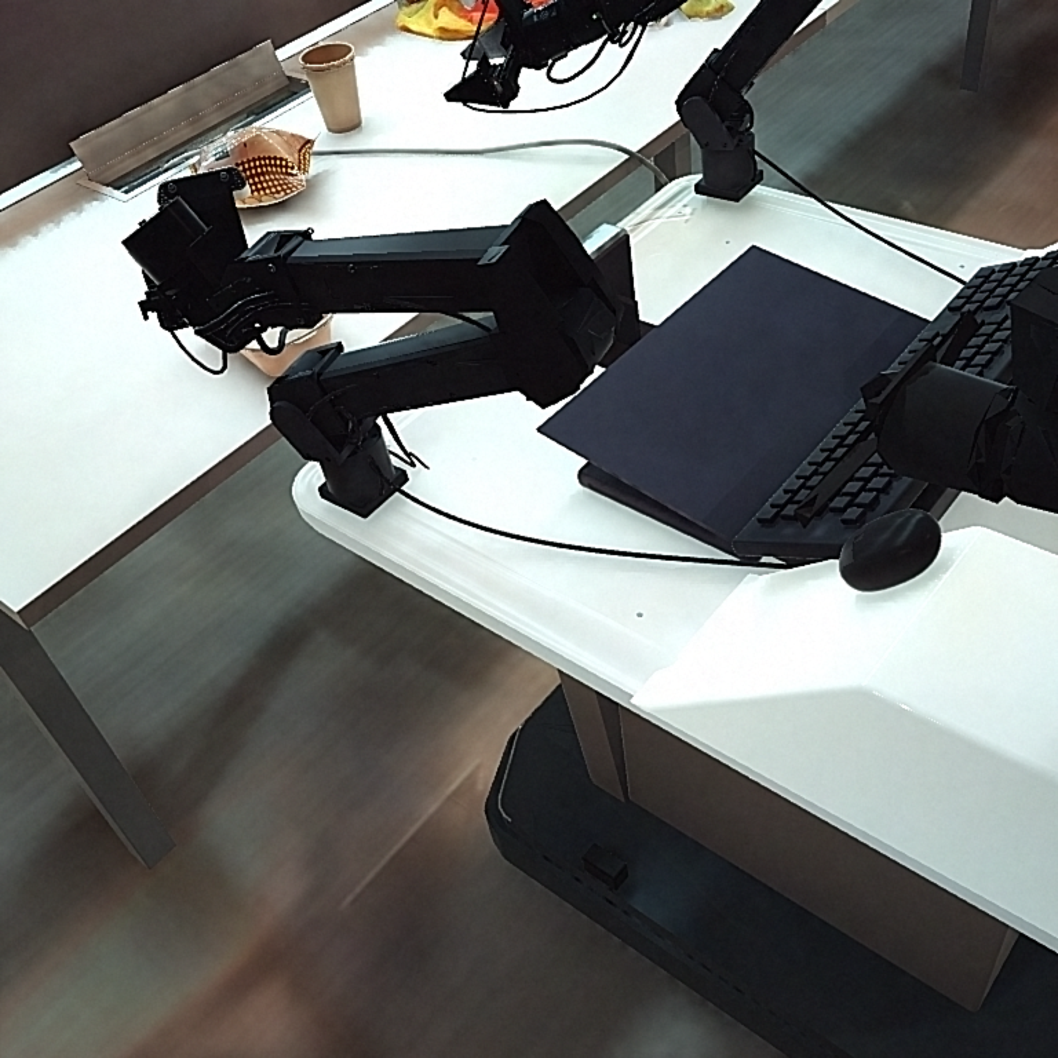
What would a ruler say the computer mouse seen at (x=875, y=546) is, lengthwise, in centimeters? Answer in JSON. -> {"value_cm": 7}
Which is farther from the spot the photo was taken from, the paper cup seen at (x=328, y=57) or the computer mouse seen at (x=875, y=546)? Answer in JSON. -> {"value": "paper cup"}
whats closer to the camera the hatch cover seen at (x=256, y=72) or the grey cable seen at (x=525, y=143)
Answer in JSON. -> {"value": "grey cable"}
